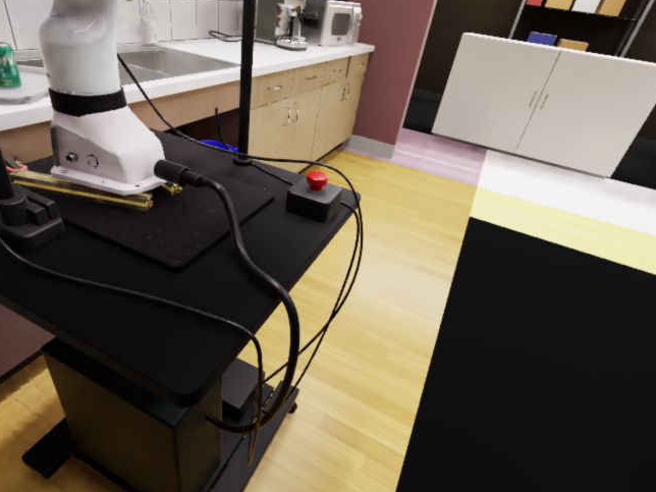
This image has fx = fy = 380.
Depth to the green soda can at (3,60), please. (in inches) 34.8 in
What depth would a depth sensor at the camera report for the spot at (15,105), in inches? 33.9 in
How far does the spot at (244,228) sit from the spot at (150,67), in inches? 58.6 in
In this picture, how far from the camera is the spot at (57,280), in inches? 19.4 in
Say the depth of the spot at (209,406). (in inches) 31.2 in
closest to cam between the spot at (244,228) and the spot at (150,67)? the spot at (244,228)
